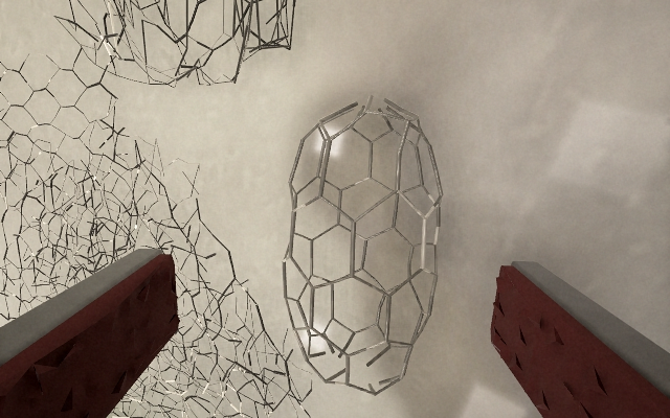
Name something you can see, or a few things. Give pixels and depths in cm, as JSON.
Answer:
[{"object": "dark wireframe mesh capsule", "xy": [110, 8], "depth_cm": 10.0}]

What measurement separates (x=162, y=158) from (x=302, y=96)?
0.07 m

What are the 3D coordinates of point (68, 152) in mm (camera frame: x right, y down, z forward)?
(-132, -28, 180)

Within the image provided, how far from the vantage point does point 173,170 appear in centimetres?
15.2

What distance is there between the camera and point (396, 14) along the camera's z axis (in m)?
0.10

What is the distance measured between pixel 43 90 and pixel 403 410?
0.698 ft

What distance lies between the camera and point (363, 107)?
0.310 feet

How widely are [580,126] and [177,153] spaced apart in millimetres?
139

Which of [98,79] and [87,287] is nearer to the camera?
[87,287]

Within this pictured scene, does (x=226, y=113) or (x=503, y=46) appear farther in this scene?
(x=226, y=113)

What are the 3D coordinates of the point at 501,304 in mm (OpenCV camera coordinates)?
(32, 18, 68)

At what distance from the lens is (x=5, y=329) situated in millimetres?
44

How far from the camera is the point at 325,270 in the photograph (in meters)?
0.13

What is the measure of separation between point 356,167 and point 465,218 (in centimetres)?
3.7

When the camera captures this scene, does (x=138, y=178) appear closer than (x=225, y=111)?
No

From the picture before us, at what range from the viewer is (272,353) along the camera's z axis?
0.14 metres

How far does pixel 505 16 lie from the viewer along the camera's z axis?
92 millimetres

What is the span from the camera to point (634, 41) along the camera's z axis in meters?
0.08
